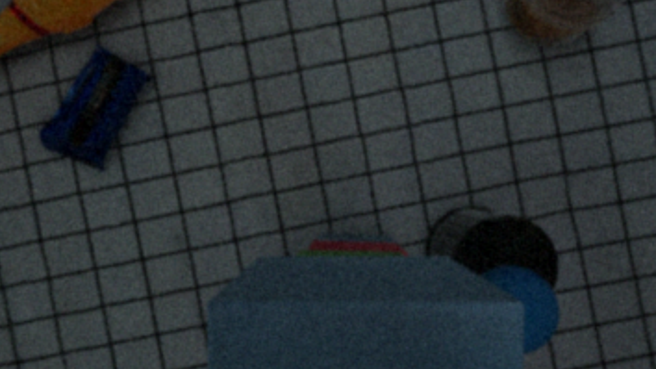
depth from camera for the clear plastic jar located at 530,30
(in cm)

It's about 44 cm away.

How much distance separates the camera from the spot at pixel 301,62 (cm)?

I'd estimate 47 cm.

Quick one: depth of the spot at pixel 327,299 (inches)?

The spot at pixel 327,299 sits about 4 in away.

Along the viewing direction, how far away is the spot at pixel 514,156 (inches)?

18 in.

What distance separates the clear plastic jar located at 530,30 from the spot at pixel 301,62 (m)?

It comes to 0.22 m.

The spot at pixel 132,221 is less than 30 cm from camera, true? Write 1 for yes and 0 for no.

0

